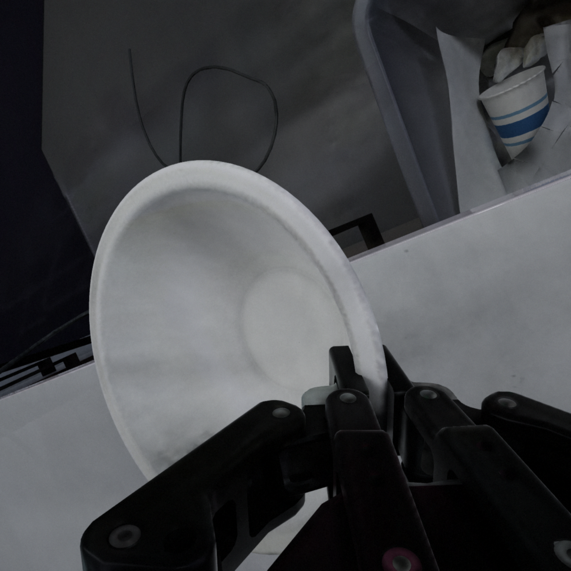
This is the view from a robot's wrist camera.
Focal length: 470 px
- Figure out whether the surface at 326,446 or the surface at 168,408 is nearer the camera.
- the surface at 326,446
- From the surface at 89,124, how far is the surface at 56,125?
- 18.1 cm
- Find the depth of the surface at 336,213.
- 120.3 cm
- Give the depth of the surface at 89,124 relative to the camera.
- 157.4 cm
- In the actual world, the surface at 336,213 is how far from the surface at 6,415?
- 86.9 cm
